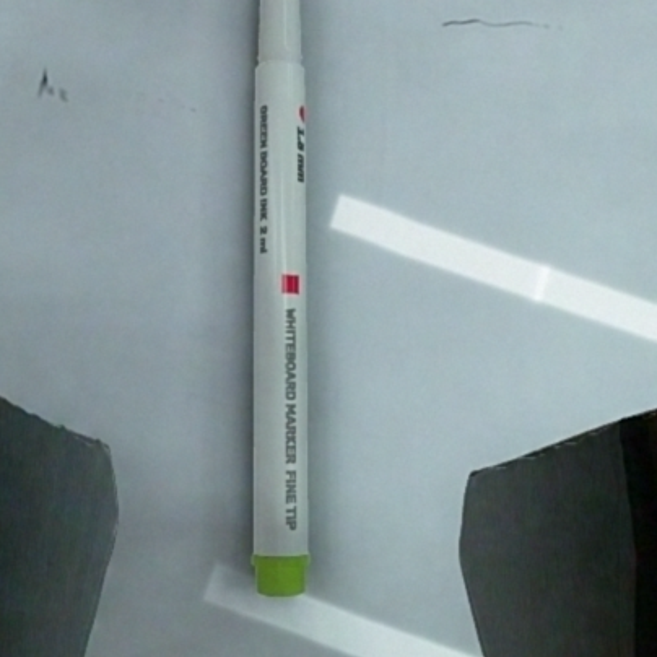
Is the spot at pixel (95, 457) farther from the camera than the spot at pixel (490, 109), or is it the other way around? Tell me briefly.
It would be the spot at pixel (490, 109).
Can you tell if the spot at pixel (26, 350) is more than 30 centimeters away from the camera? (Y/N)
N.
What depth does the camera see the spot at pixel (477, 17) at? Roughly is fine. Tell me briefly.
I'd estimate 17 centimeters.
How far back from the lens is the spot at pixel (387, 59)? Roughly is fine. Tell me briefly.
I'd estimate 17 centimeters.
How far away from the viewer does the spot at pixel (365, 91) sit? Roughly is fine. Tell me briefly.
Approximately 16 centimeters.
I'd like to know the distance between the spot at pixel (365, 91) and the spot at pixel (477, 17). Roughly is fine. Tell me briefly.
It comes to 3 centimeters.
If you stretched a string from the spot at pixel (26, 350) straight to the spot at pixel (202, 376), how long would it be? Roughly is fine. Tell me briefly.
Close to 3 centimeters.
